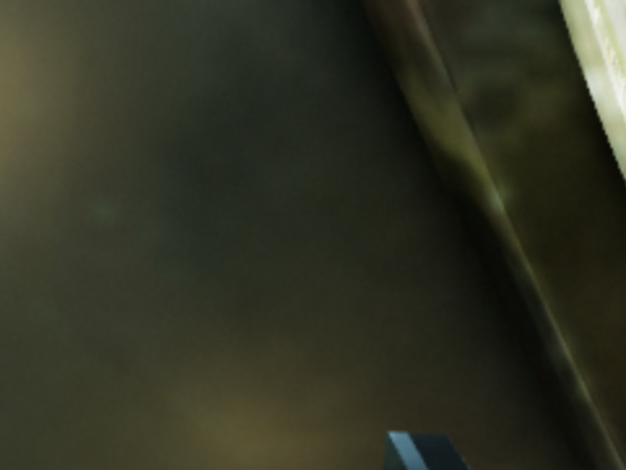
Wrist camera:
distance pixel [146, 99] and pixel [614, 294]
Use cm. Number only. 11.7
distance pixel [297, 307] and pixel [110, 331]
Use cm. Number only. 5.2
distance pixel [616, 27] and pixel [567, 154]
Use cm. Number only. 3.1
